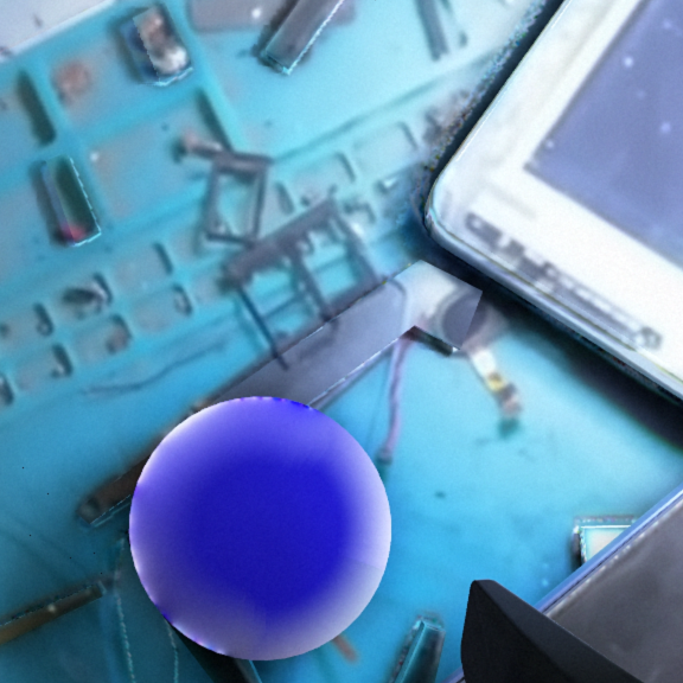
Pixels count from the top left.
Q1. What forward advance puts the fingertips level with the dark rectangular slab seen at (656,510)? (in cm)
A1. About 4.1 cm, forward only.

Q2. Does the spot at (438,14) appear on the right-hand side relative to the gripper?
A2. yes

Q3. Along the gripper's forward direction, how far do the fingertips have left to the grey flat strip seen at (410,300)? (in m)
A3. 0.074 m in the pointing direction.

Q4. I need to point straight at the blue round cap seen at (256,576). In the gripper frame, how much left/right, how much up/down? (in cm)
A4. The sideways and vertical offset from the gripper's axis to the blue round cap seen at (256,576) is 0.5 cm to the right and 2.0 cm down.

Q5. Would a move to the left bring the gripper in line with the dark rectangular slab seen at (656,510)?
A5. no

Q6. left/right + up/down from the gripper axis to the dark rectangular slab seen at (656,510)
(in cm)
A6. The in-plane displacement from the gripper axis to the dark rectangular slab seen at (656,510) amounts to 8.2 cm to the right and 1.1 cm down.

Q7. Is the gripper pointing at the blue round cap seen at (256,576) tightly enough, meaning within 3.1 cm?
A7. yes

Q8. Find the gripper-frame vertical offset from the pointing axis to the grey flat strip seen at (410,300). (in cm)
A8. In the gripper frame, the vertical correction needed to align with the grey flat strip seen at (410,300) is 1.9 cm up.

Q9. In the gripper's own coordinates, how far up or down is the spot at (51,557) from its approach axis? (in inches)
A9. The gripper's vertical error to the spot at (51,557), expressed in its own frame, is 1.3 in down.

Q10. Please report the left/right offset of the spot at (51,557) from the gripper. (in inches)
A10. Roughly 1.5 in to the left for the spot at (51,557).

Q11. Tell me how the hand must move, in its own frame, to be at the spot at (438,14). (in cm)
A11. The hand-frame displacement from the fingertips to the spot at (438,14) is 4.6 cm to the right, 6.9 cm up and 10.8 cm forward.

